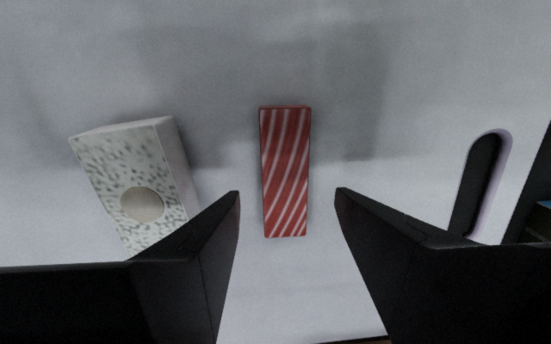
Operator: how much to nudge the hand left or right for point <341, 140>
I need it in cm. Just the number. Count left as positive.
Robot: -3.2
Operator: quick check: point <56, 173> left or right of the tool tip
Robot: left
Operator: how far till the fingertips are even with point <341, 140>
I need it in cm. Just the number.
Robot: 2.5
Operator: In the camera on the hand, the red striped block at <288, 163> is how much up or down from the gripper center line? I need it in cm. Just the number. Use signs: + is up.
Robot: +1.2
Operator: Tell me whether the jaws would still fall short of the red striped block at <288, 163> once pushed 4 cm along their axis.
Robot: no
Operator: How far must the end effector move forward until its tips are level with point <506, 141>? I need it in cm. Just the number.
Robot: 2.7
